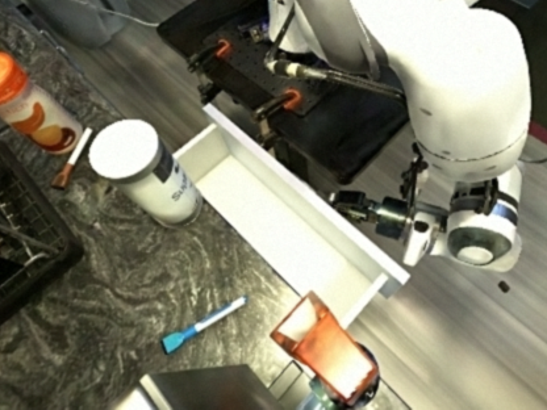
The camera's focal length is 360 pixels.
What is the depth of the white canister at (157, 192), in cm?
46.3
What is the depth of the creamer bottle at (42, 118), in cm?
54.4
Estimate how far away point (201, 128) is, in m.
1.66
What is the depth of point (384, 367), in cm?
118.2
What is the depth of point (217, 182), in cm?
79.5
